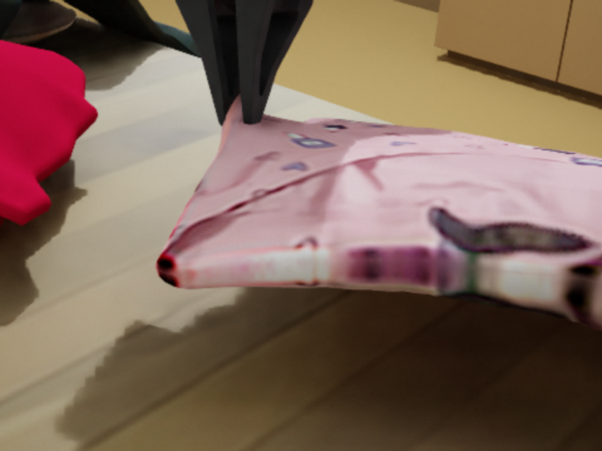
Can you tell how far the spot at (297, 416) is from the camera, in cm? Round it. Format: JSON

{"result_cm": 48}

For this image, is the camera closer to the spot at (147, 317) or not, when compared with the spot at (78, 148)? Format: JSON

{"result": true}

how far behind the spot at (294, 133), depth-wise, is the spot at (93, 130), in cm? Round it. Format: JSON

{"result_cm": 21}

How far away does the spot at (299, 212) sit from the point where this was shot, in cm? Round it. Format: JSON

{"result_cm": 47}

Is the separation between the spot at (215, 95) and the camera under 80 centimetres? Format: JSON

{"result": true}

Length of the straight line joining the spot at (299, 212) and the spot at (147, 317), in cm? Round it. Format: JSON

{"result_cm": 12}

